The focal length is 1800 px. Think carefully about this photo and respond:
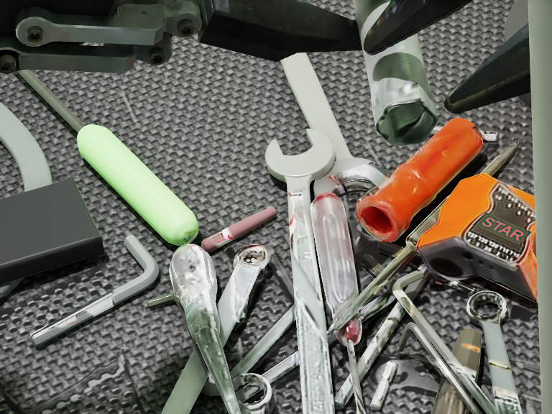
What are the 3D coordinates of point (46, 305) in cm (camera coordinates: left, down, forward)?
(9.9, 4.2, 77.9)

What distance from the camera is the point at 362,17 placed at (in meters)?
0.549

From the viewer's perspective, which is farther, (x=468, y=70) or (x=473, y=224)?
(x=468, y=70)

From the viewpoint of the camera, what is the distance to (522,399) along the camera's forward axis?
0.709 metres

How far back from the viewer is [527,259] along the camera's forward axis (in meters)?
0.733

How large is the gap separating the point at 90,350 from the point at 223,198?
10.3 centimetres

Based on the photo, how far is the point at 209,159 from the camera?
83.7 centimetres

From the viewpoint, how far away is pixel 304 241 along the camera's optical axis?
2.541 ft

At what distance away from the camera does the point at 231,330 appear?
29.30 inches

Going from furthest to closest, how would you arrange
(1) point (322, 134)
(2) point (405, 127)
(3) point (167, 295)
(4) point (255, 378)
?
(1) point (322, 134) → (3) point (167, 295) → (4) point (255, 378) → (2) point (405, 127)

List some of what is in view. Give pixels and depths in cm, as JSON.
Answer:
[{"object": "small ring wrench", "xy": [239, 275], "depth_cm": 76.4}, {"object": "clear screwdriver", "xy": [336, 295], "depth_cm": 74.1}, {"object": "long hex key", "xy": [405, 280], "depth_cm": 74.2}, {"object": "small grey box", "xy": [31, 234], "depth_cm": 78.7}, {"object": "long combination wrench", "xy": [319, 389], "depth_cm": 71.4}]

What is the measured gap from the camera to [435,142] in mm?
796

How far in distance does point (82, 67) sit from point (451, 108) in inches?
4.35

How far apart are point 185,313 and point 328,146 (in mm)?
119

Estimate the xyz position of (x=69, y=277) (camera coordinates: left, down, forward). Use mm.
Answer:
(91, 31, 789)

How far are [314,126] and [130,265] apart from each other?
11.2 centimetres

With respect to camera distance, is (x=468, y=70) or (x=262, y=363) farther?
(x=468, y=70)

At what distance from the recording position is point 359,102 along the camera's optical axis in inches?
33.63
